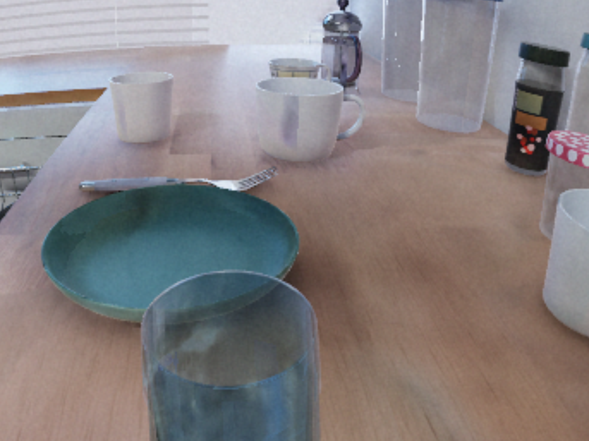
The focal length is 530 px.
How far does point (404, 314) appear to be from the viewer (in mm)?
347

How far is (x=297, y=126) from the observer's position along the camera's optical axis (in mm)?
573

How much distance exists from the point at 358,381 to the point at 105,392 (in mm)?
141

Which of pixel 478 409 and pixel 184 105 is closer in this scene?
pixel 478 409

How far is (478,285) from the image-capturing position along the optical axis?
1.261 feet

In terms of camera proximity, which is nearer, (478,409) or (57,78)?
(478,409)

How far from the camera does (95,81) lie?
102.4 cm

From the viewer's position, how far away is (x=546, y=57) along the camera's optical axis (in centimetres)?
54.7

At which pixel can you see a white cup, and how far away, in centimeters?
[150, 122], 63.0 centimeters

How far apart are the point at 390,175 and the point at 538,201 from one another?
171 mm

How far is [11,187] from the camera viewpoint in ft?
3.276

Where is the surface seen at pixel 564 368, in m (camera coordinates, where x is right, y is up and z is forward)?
(0.176, -0.093, 0.300)

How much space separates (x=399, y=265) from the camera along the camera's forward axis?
16.00 inches

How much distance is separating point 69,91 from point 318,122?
2.046 ft

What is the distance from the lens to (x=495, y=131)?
0.792m

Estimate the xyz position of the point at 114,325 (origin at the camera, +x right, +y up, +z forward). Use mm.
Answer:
(-114, -67, 316)

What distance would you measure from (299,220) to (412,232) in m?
0.102
